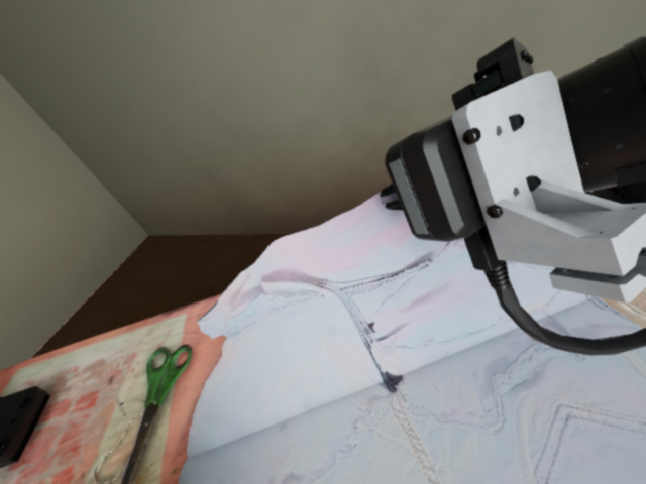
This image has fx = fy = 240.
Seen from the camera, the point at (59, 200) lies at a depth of 135.0 cm.
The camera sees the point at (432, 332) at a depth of 24.0 cm.
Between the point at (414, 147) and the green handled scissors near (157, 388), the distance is 35.4 cm.
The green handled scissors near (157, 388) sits 27.2 cm from the camera.
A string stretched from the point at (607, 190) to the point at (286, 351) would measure 51.2 cm.
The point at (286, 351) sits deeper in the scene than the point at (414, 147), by 15.2 cm.
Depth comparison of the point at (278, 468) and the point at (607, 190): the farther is the point at (607, 190).
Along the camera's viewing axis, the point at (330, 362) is 23.3 cm out.
